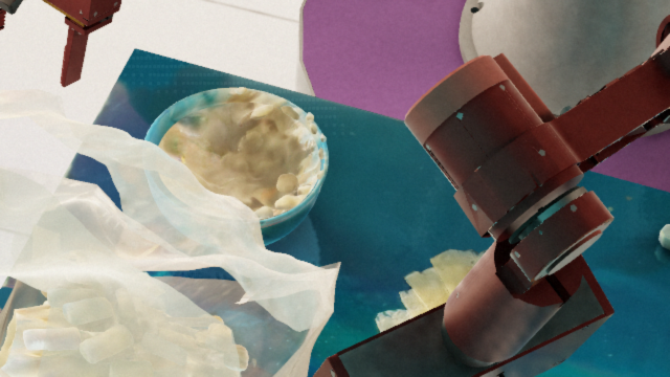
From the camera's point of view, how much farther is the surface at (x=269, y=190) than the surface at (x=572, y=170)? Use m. About 0.4 m.
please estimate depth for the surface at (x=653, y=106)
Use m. About 1.3 m.
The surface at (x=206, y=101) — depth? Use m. About 1.7 m.
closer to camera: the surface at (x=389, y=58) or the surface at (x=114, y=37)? The surface at (x=389, y=58).
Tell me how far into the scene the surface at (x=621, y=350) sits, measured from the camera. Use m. About 1.6 m.
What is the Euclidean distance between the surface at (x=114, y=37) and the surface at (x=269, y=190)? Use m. About 1.2 m.
